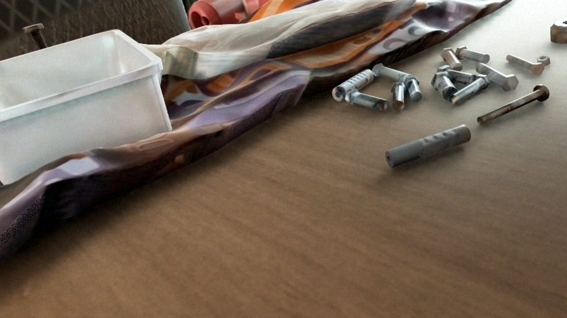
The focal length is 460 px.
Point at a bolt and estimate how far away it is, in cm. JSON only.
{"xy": [538, 68], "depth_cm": 31.4}
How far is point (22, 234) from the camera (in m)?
0.234
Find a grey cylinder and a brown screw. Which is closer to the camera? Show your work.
Grey cylinder: at (459, 133), depth ≈ 24.1 cm
Brown screw: at (541, 91), depth ≈ 27.2 cm
Depths: 24.1 < 27.2
Answer: grey cylinder
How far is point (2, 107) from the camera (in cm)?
37.9
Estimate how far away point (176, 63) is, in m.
0.390
